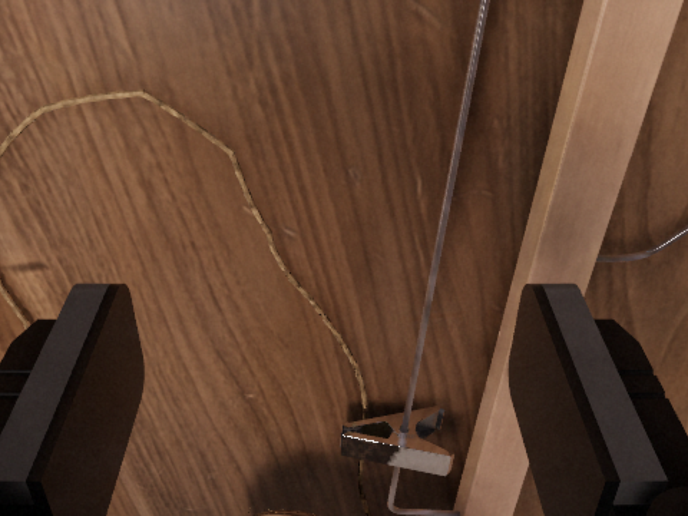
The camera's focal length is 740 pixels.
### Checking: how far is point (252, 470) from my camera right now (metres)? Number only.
0.370

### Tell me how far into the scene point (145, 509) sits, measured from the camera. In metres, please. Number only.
0.387

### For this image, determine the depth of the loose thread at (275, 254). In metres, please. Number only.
0.287

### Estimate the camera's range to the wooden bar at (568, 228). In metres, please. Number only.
0.264

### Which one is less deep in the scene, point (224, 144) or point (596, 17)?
point (596, 17)

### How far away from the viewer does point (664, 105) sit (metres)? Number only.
0.257

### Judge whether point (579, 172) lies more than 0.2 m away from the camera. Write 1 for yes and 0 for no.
1

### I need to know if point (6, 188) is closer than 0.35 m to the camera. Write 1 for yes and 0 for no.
1

